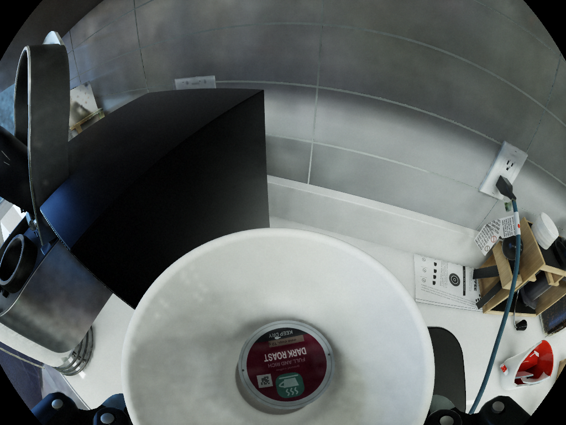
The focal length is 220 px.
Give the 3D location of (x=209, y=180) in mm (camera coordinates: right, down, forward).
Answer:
(-60, -26, 171)

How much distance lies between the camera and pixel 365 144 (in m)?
0.351

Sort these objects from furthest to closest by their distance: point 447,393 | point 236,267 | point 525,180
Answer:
point 525,180 → point 447,393 → point 236,267

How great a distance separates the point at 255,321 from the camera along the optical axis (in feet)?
0.380

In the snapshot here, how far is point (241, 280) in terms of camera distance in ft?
0.280

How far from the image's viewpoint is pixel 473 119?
0.237 metres

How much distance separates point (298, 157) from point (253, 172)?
19.1cm

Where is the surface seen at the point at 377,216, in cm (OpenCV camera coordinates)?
(19.1, 0.8, 41.8)

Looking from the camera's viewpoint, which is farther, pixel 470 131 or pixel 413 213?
pixel 413 213

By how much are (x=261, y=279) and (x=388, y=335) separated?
5.5 centimetres

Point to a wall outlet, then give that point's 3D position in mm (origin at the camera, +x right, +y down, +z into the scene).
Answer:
[509,164], at (404, -86, 238)

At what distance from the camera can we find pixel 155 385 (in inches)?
1.77

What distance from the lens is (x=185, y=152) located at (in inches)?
5.29

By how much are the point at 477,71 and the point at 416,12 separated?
12.3 centimetres

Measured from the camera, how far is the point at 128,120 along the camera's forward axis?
17.7 cm

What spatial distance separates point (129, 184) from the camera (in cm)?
9.9

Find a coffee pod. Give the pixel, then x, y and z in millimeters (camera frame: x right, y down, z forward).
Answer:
[301,375], at (9, 81, 89)

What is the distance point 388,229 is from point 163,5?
25.95 inches

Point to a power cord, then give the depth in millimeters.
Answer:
(510, 206), 228 millimeters

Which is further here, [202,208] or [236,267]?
[202,208]

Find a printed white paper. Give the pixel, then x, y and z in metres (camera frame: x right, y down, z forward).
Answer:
(462, 294), at (0.406, 0.184, 0.360)
